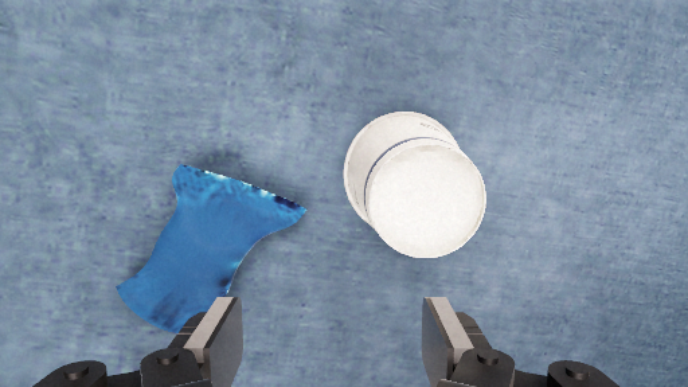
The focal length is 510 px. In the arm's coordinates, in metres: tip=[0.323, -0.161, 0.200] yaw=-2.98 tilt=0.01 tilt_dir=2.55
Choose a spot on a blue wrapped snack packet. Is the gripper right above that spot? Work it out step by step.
Blue wrapped snack packet: at (214, 226)
Going straight down, the gripper lands at: (336, 215)
Offset right in the image ≈ -0.070 m
Offset up in the image ≈ -0.001 m
Image right, in the arm's axes = (cos(yaw), sin(yaw)) = (cos(-2.98), sin(-2.98)) = (-0.987, -0.161)
Image up, in the arm's axes = (-sin(yaw), cos(yaw)) = (0.161, -0.987)
Move = offset right * image right + offset up * image up = -0.070 * (-0.987, -0.161) + (-0.001) * (0.161, -0.987) = (0.069, 0.012) m
Goal = tip + move = (0.323, -0.161) + (0.069, 0.012) = (0.392, -0.149) m
Length of the move = sqrt(0.069^2 + 0.012^2) = 0.070 m
Lined up (within 0.02 m)? 0.070 >= 0.02, so no
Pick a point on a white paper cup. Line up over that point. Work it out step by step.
White paper cup: at (383, 159)
Going straight down, the gripper lands at: (336, 215)
Offset right in the image ≈ 0.023 m
Offset up in the image ≈ 0.045 m
Image right, in the arm's axes = (cos(yaw), sin(yaw)) = (cos(-2.98), sin(-2.98)) = (-0.987, -0.161)
Image up, in the arm's axes = (-sin(yaw), cos(yaw)) = (0.161, -0.987)
Move = offset right * image right + offset up * image up = 0.023 * (-0.987, -0.161) + 0.045 * (0.161, -0.987) = (-0.015, -0.048) m
Goal = tip + move = (0.323, -0.161) + (-0.015, -0.048) = (0.308, -0.209) m
Length of the move = sqrt((-0.015)^2 + (-0.048)^2) = 0.050 m
Lined up before the move (within 0.02 m)? 0.050 >= 0.02, so no
